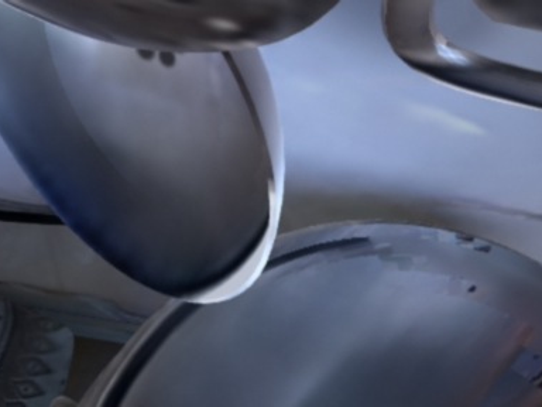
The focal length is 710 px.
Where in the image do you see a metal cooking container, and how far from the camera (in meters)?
(98, 393), 0.249 meters

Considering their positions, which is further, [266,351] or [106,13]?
[266,351]

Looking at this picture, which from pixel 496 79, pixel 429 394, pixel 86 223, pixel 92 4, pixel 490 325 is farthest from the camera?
pixel 490 325

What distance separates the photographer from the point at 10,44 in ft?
0.520

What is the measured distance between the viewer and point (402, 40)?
0.137 m

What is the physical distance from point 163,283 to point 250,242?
28mm

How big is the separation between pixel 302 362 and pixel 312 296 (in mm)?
28

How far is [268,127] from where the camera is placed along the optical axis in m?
0.118

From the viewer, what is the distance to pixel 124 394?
9.63 inches

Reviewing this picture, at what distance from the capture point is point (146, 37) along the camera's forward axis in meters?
0.109

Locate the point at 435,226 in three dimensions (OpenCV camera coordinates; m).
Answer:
(0.070, 0.010, 0.305)

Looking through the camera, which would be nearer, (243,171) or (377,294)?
(243,171)

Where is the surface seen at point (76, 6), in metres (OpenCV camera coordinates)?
(-0.028, -0.028, 0.100)

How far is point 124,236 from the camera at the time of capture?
0.570 ft

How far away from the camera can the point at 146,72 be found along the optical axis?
16.5 centimetres

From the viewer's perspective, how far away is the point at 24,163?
171 mm

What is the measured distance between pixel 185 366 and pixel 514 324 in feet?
0.403

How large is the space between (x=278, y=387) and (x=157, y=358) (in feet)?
0.149
